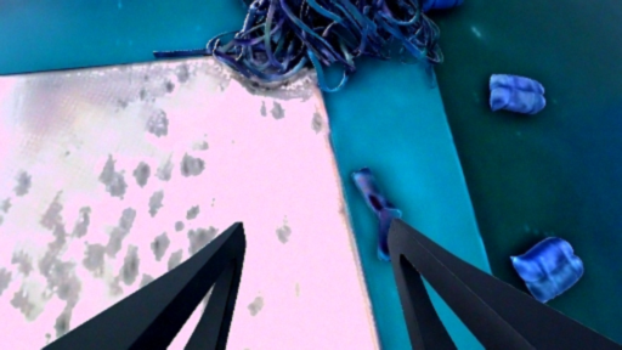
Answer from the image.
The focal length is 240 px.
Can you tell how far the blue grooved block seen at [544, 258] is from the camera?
roughly 186 millimetres

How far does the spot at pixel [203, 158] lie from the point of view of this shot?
roughly 174 millimetres

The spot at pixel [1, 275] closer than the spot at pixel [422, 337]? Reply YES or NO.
NO

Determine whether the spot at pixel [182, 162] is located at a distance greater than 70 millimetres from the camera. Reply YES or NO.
YES

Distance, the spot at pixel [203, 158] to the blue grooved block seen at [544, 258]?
roughly 271 millimetres

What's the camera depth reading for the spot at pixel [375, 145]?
roughly 195 millimetres

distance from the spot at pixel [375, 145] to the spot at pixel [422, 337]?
roughly 141 millimetres

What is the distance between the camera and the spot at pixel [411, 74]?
roughly 216 millimetres

